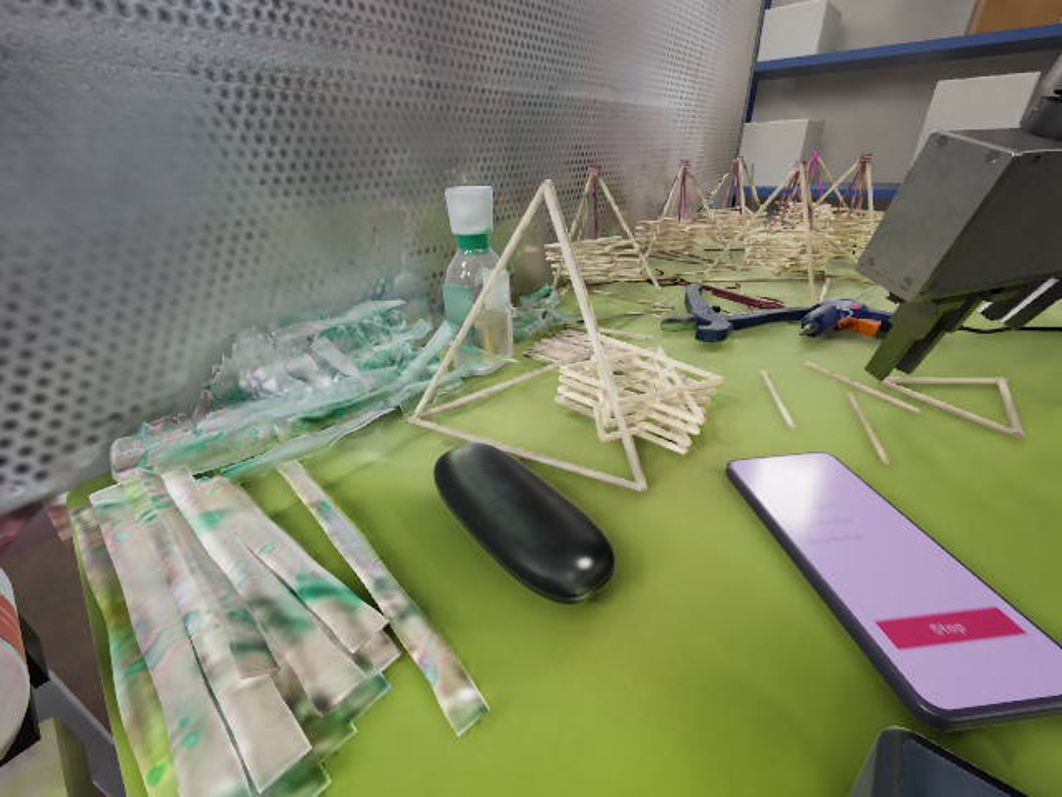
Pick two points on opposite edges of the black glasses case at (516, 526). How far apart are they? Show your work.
Real size: about 5.0 cm
Edge pixels: (489, 554), (555, 488)
Apparent size = sqrt((555 - 489)^2 + (554 - 488)^2) = 93 px
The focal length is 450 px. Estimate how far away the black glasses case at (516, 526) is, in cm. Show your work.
Depth = focal length * real size / apparent size = 450 * 5.0 / 93 = 24.2 cm
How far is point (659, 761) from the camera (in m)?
0.160
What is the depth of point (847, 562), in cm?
21.9
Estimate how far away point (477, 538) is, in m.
0.236
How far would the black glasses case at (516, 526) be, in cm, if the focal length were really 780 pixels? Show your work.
Depth = focal length * real size / apparent size = 780 * 5.0 / 93 = 41.9 cm
